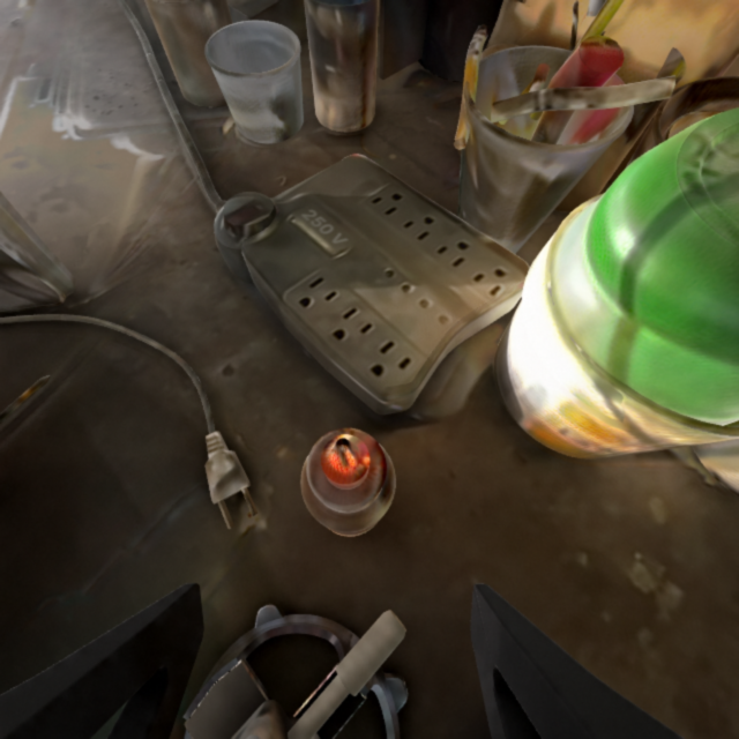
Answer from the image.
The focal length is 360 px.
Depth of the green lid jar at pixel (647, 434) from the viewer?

13.4 centimeters

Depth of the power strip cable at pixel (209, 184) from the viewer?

26.6 centimeters

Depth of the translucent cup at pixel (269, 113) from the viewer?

27.0 centimeters

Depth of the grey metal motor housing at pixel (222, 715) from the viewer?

13.1 centimeters

